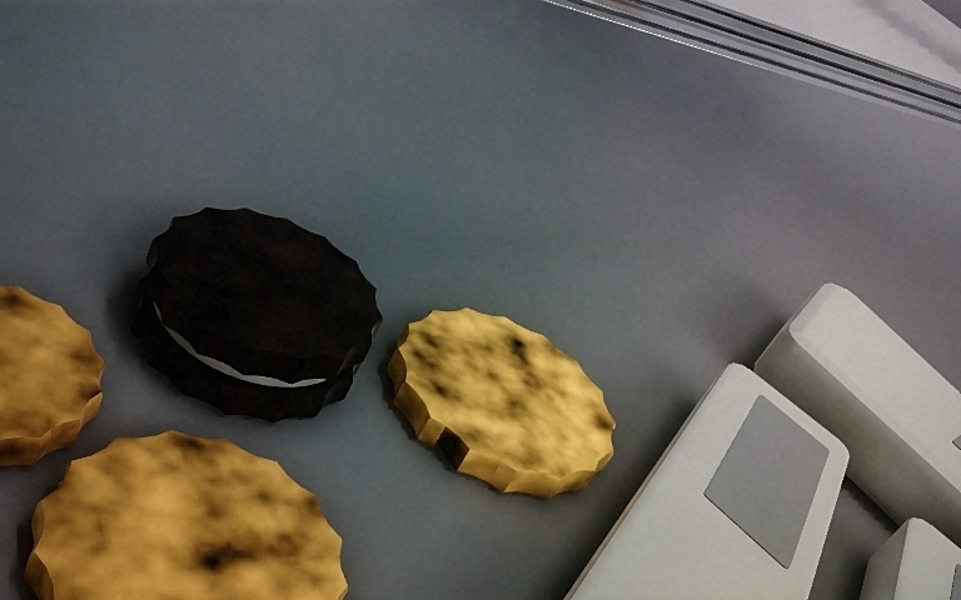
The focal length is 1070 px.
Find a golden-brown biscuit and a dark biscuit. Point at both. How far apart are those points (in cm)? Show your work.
Golden-brown biscuit: pixel (454, 384), depth ≈ 21.8 cm
Dark biscuit: pixel (219, 304), depth ≈ 18.9 cm
Gap across the image ≈ 4.4 cm
Depth gap = 21.8 - 18.9 = 2.9 cm
Distance = sqrt(gap across the image^2 + depth gap^2) = sqrt(4.4^2 + 2.9^2) = 5.3 cm
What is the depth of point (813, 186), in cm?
44.7
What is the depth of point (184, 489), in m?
0.166
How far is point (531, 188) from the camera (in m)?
0.325
